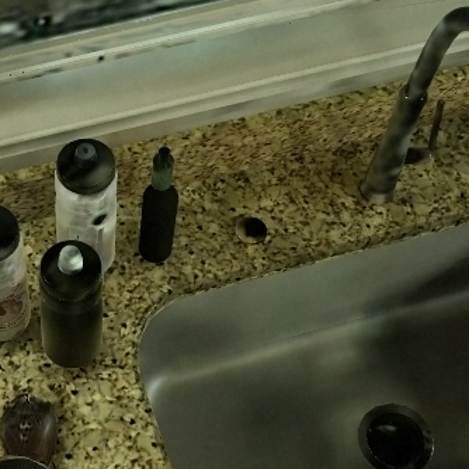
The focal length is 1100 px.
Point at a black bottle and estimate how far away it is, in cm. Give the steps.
Location: (70, 333)
Edge pixels: (40, 323), (102, 320)
Span in pixels = √((102 − 40)² + (323 − 320)²) = 62 px
Actual span ≈ 7.0 cm
Depth = focal length × actual span / span in pixels = 1100 × 7.0 / 62 = 124.2 cm
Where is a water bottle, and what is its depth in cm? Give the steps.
Location: (87, 218)
Edge pixels: (56, 204), (116, 206)
Span in pixels = √((116 − 56)² + (206 − 204)²) = 60 px
Actual span ≈ 7.0 cm
Depth = focal length × actual span / span in pixels = 1100 × 7.0 / 60 = 128.3 cm
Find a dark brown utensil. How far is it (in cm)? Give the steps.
Location: (28, 412)
Edge pixels: (1, 420), (58, 433)
Span in pixels = √((58 − 1)² + (433 − 420)²) = 58 px
Actual span ≈ 6.9 cm
Depth = focal length × actual span / span in pixels = 1100 × 6.9 / 58 = 130.9 cm
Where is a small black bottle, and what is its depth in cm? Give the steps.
Location: (163, 207)
Edge pixels: (142, 202), (178, 205)
Span in pixels = √((178 − 142)² + (205 − 202)²) = 36 px
Actual span ≈ 4.3 cm
Depth = focal length × actual span / span in pixels = 1100 × 4.3 / 36 = 131.4 cm
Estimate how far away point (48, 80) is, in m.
1.302
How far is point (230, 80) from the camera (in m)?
1.302
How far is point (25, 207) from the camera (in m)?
1.400
